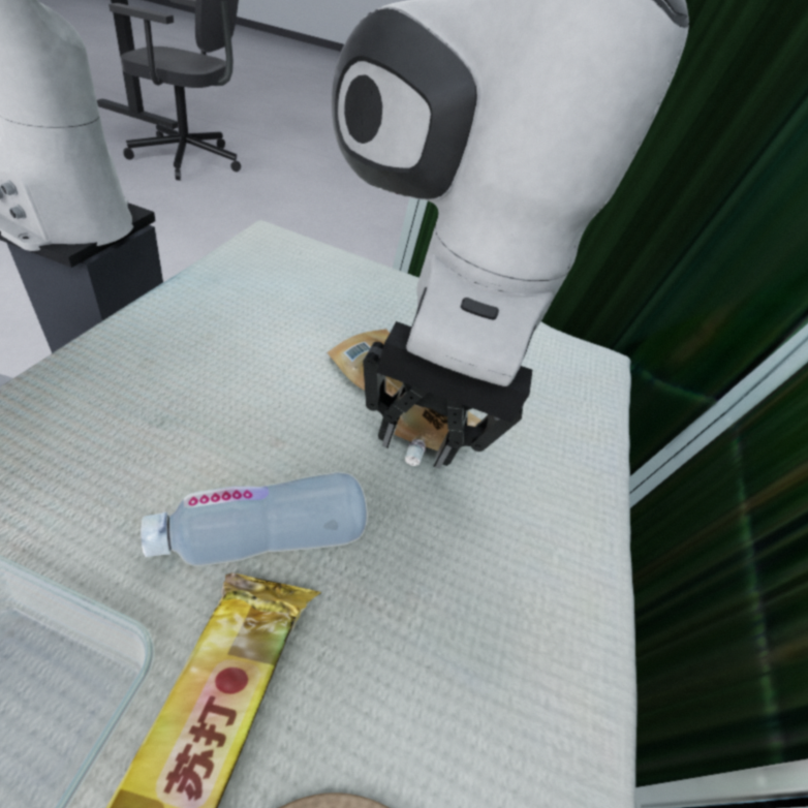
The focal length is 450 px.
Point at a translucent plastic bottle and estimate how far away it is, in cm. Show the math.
Location: (323, 506)
Edges: (261, 486), (271, 551)
Apparent span = sqrt((271 - 261)^2 + (551 - 486)^2) = 66 px
True span ≈ 4.9 cm
Distance = focal length * true span / apparent span = 450 * 4.9 / 66 = 33.4 cm
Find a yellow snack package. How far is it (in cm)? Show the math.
Location: (208, 690)
Edges: (148, 729), (232, 773)
Apparent span = sqrt((232 - 148)^2 + (773 - 729)^2) = 95 px
True span ≈ 5.1 cm
Distance = focal length * true span / apparent span = 450 * 5.1 / 95 = 24.2 cm
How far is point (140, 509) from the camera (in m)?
0.379
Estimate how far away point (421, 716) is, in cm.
30.7
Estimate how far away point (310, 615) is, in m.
0.341
